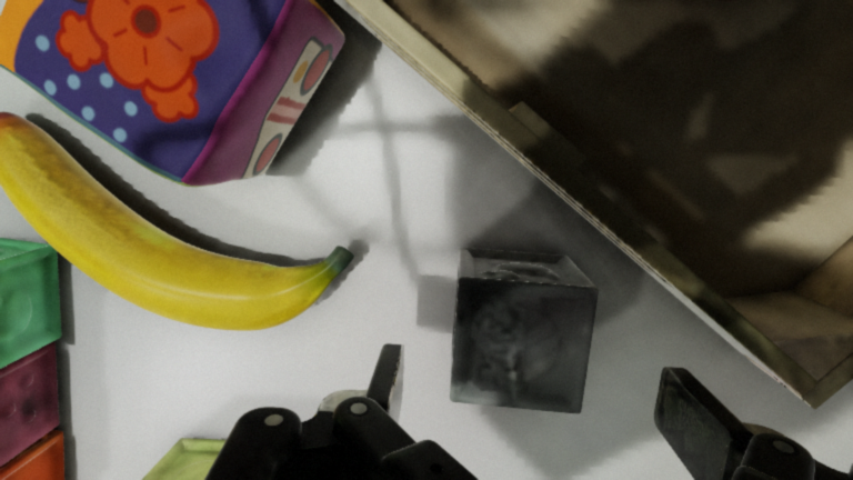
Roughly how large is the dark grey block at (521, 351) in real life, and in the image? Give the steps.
Physical span ~ 7.4 cm
Edge pixels: (517, 407), (530, 252)
Span in pixels = sqrt((530 - 517)**2 + (407 - 252)**2) = 156 px
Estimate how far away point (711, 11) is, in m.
0.194
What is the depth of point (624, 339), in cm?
23.3
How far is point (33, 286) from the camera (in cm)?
23.6
